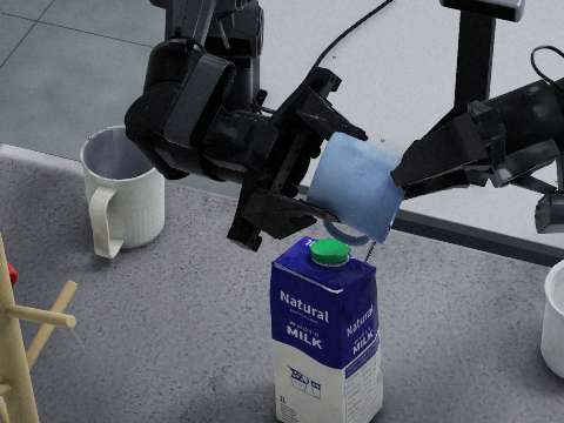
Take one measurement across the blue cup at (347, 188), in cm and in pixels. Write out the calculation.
Real span ≈ 7.0 cm
Endpoints: (313, 175), (398, 209)
Span in the image = √((398 − 313)² + (209 − 175)²) = 92 px
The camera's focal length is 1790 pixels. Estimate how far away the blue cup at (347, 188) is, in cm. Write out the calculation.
Depth = focal length × real span / span in the image = 1790 × 7.0 / 92 = 136.2 cm
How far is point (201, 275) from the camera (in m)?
1.778
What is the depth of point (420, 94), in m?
2.154
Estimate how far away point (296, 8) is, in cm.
227.6
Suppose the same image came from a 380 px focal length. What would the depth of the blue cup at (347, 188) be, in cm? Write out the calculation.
Depth = focal length × real span / span in the image = 380 × 7.0 / 92 = 28.9 cm
